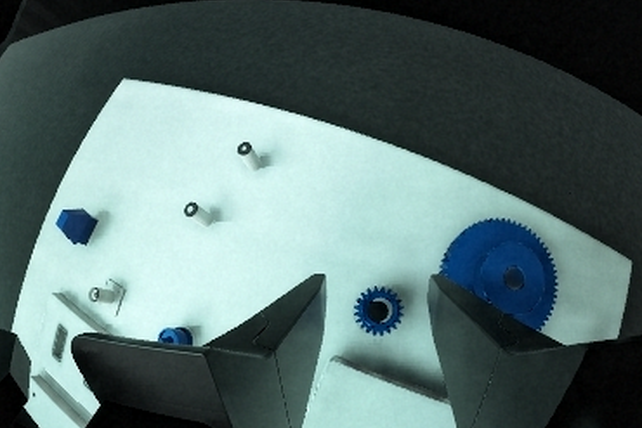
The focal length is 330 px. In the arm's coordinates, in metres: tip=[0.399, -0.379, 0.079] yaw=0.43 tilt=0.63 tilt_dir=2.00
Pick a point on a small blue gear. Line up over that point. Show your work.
Small blue gear: at (384, 324)
Where the gripper would land: (374, 294)
Error right in the picture ≈ 0.004 m
Error up in the picture ≈ -0.013 m
Picture right, in the arm's axes = (cos(yaw), sin(yaw)) = (cos(0.43), sin(0.43)) = (0.909, 0.417)
Picture up, in the arm's axes = (-sin(yaw), cos(yaw)) = (-0.417, 0.909)
Move = error right · picture right + error up · picture up = 0.004 · (0.909, 0.417) + (-0.013) · (-0.417, 0.909) = (0.009, -0.010) m
Target = tip + move = (0.399, -0.379) + (0.009, -0.010) = (0.408, -0.389) m
Length of the move = √(0.009² + (-0.010)²) = 0.013 m
Lined up already (within 0.02 m)? 0.013 < 0.02, so yes
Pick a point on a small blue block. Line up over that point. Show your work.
Small blue block: at (78, 220)
Where the gripper would land: (374, 294)
Error right in the picture ≈ -0.172 m
Error up in the picture ≈ 0.037 m
Picture right, in the arm's axes = (cos(yaw), sin(yaw)) = (cos(0.43), sin(0.43)) = (0.909, 0.417)
Picture up, in the arm's axes = (-sin(yaw), cos(yaw)) = (-0.417, 0.909)
Move = error right · picture right + error up · picture up = -0.172 · (0.909, 0.417) + 0.037 · (-0.417, 0.909) = (-0.172, -0.038) m
Target = tip + move = (0.399, -0.379) + (-0.172, -0.038) = (0.227, -0.417) m
Length of the move = √((-0.172)² + (-0.038)²) = 0.176 m
Lined up already (within 0.02 m)? 0.176 ≥ 0.02, so no
